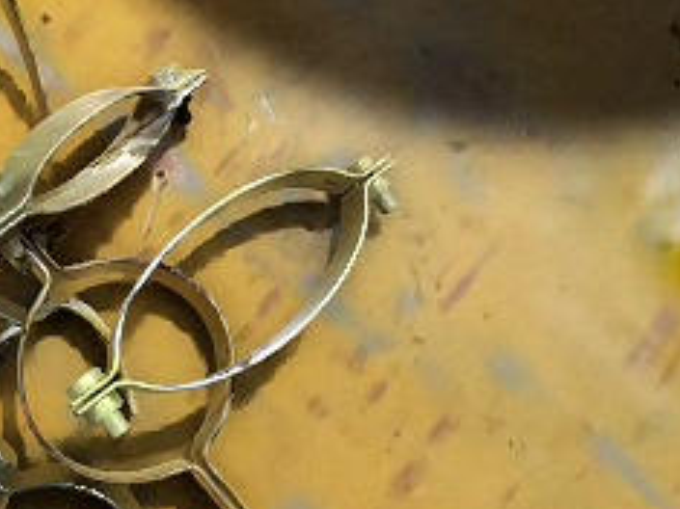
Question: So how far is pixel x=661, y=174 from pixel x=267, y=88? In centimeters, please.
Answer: About 14.2 centimeters apart.

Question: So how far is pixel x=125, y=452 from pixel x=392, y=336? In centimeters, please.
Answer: About 10.0 centimeters apart.

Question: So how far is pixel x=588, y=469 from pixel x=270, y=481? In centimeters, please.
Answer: About 10.7 centimeters apart.

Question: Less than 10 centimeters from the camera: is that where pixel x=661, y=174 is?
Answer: no

